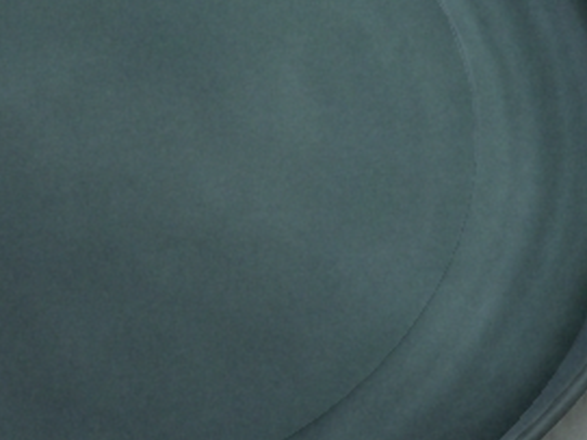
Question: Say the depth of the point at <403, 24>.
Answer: Roughly 471 mm.

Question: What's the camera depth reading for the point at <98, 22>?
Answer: Roughly 470 mm.

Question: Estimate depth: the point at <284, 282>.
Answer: Roughly 434 mm.

